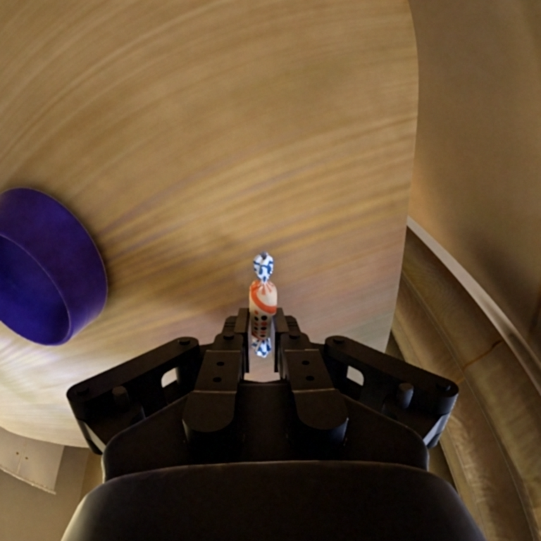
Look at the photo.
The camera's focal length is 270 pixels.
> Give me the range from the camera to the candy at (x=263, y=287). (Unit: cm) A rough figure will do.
14 centimeters
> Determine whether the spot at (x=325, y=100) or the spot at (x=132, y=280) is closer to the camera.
the spot at (x=325, y=100)
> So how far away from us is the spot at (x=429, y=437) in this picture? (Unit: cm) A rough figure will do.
6 centimeters
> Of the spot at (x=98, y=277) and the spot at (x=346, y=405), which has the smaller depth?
the spot at (x=346, y=405)
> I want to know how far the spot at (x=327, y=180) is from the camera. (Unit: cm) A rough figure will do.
14 centimeters
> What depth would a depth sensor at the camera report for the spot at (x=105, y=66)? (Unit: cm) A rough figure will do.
9 centimeters
